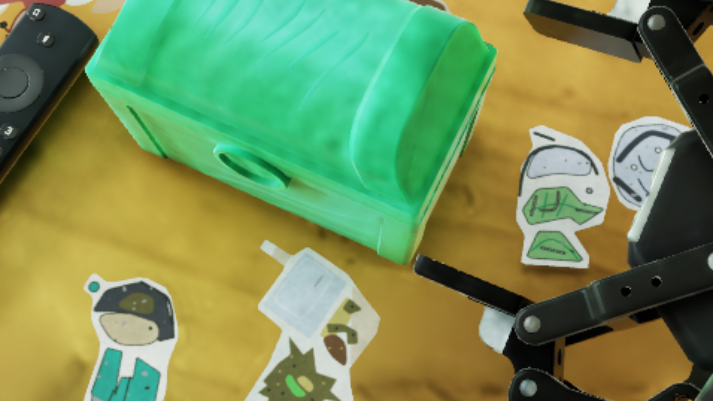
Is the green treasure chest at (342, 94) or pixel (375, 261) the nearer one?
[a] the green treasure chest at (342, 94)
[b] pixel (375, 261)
a
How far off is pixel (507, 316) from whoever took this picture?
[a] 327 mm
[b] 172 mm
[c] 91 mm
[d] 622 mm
a
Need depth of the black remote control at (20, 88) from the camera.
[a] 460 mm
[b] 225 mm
a
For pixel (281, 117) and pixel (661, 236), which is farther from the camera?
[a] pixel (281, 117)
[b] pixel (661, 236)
a
